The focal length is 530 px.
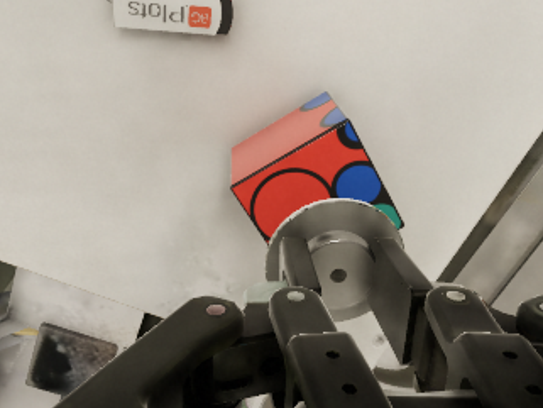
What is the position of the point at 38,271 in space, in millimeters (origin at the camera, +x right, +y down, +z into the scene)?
(-137, 40, 299)

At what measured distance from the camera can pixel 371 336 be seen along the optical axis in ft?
1.088

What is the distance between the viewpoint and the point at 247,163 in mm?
240

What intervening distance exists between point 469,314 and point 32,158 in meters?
0.234

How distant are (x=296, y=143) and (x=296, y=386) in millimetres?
144

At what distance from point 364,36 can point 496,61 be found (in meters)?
0.066

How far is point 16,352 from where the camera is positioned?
0.847 metres

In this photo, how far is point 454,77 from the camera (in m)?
0.273

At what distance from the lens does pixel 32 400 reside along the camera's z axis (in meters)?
0.889

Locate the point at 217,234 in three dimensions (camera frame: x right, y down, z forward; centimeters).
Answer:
(-3.2, 1.8, 29.7)

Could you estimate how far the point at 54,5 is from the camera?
9.69 inches

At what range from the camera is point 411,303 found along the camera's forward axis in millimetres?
133

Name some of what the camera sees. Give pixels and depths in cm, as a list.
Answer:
- white usb stick [202,9]: 24.3 cm

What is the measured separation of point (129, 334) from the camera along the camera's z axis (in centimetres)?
84.5

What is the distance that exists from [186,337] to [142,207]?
194 millimetres
